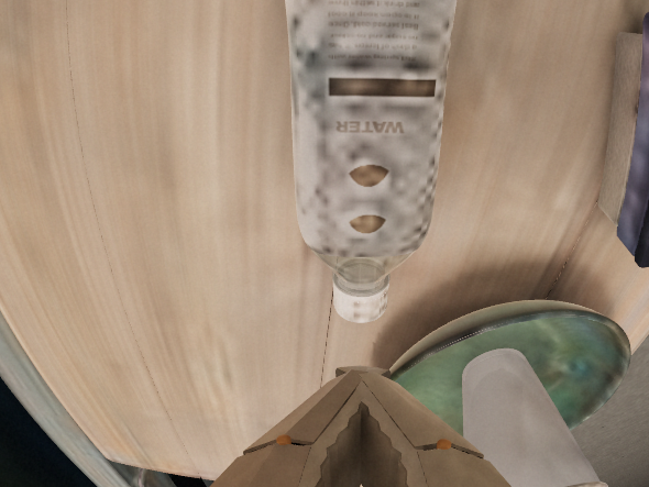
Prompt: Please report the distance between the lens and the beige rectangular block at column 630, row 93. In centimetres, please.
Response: 14.4 centimetres.

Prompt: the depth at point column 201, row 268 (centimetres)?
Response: 24.0 centimetres.

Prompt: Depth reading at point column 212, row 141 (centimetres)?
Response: 19.1 centimetres.

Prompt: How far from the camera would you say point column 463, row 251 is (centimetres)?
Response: 22.6 centimetres.

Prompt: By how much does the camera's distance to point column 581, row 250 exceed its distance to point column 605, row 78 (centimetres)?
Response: 6.5 centimetres.

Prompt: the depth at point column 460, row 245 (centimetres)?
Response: 22.4 centimetres.

